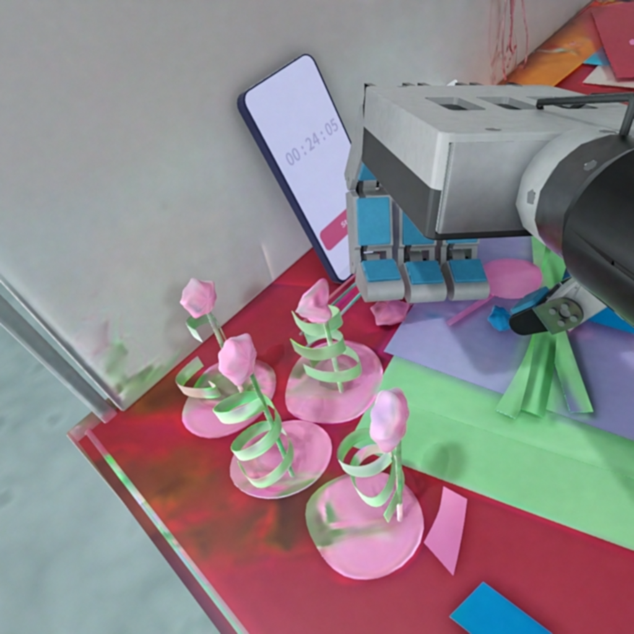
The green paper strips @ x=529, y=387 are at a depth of 29 cm.
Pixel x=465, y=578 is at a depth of 24 cm.
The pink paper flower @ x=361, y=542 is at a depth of 26 cm.
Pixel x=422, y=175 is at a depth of 18 cm.
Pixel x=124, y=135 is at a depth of 28 cm.
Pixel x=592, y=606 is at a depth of 22 cm.
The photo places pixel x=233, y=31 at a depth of 31 cm.
